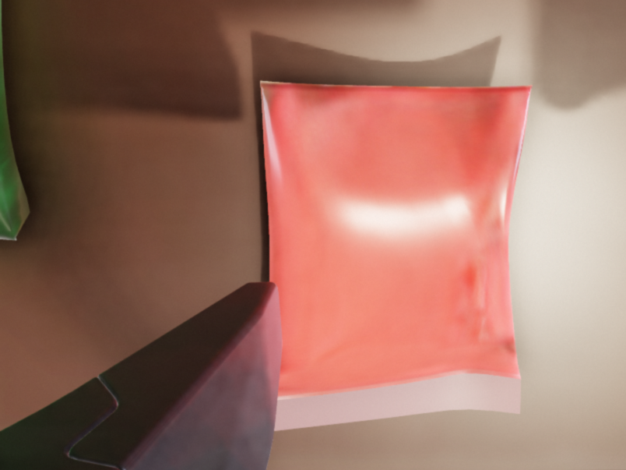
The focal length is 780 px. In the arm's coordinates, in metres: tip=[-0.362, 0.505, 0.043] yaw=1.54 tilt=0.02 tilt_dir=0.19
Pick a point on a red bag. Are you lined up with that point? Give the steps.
Red bag: at (399, 332)
Where the gripper would land: (463, 227)
Gap right in the picture ≈ -0.011 m
Gap up in the picture ≈ -0.023 m
Picture right, in the arm's axes = (cos(yaw), sin(yaw)) = (cos(1.54), sin(1.54)) = (0.031, 1.000)
Picture up, in the arm's axes = (-sin(yaw), cos(yaw)) = (-1.000, 0.031)
Move = gap right × picture right + gap up × picture up = -0.011 × (0.031, 1.000) + (-0.023) × (-1.000, 0.031) = (0.023, -0.012) m
Target = tip + move = (-0.362, 0.505) + (0.023, -0.012) = (-0.339, 0.493) m
Distance to move = √(0.023² + (-0.012)²) = 0.026 m
Lined up (within 0.02 m)? 0.026 ≥ 0.02, so no
